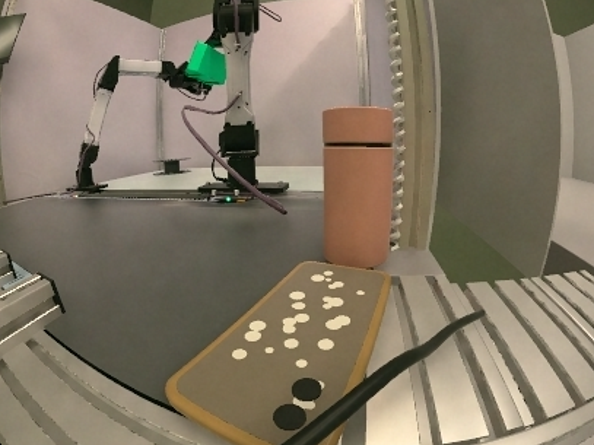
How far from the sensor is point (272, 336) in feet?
0.41

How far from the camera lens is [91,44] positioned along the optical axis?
786 mm

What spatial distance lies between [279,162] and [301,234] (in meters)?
1.07

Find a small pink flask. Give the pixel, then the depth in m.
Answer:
[364,130], 0.182 m

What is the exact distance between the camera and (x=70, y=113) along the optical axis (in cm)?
79.7

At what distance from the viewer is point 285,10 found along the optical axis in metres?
1.10

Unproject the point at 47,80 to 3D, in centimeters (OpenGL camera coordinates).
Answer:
(-104.8, 55.7, -62.9)

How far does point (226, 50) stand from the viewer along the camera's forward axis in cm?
42.6

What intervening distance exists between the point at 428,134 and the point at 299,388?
222 mm

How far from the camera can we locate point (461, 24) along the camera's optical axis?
15.91 inches

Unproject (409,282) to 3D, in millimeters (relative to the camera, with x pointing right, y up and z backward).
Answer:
(86, -47, -188)

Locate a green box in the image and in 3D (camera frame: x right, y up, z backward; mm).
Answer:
(215, 60), at (-283, 550, -756)

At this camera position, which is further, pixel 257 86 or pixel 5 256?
pixel 257 86

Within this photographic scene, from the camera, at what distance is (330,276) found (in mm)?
185

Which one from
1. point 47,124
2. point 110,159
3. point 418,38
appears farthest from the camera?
point 110,159

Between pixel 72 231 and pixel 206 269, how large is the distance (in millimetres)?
286

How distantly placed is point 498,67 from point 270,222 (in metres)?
0.48

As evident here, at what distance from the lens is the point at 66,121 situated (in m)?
0.79

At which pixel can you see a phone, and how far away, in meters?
(231,387), 0.092 meters
